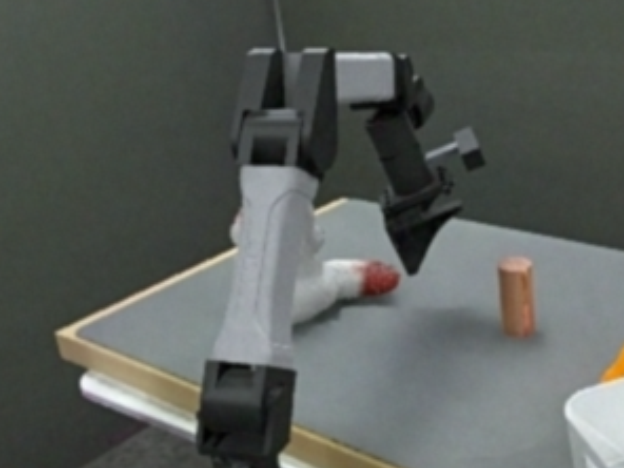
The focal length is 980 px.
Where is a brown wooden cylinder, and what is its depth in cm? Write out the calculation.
Pixel: (517, 289)
Endpoints: (514, 257), (519, 337)
Span in the image = sqrt((519 - 514)**2 + (337 - 257)**2) = 80 px
True span ~ 10.4 cm
Distance from the camera = focal length * true span / span in the image = 980 * 10.4 / 80 = 127.4 cm
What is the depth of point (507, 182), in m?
2.429
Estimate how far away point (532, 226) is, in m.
2.430
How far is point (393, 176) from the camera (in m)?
1.254
